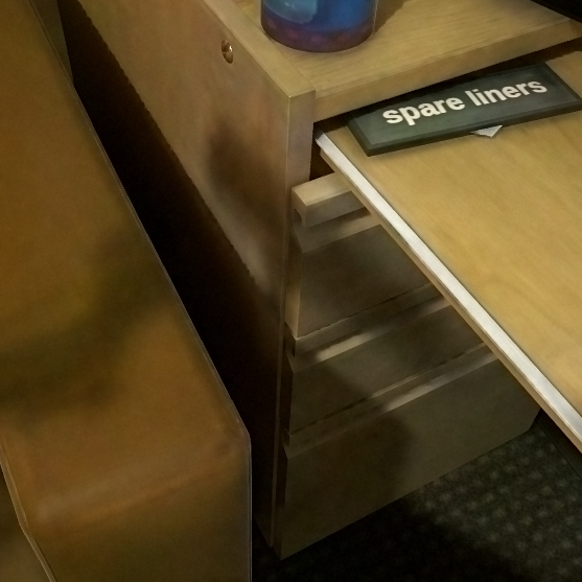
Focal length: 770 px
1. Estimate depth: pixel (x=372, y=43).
It's about 48.3 cm away.
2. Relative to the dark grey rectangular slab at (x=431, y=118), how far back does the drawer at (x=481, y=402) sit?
40.3 cm, approximately.
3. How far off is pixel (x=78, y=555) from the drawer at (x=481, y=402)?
It's about 63.0 cm.
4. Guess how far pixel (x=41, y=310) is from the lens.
Its depth is about 37.7 cm.
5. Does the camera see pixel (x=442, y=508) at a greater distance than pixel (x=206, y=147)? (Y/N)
Y.
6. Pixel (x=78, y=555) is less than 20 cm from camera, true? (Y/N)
N.
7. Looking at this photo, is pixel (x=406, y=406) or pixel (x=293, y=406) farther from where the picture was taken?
The farther one is pixel (x=406, y=406).
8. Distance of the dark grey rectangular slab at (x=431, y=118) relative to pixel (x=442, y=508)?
Approximately 72.9 cm.
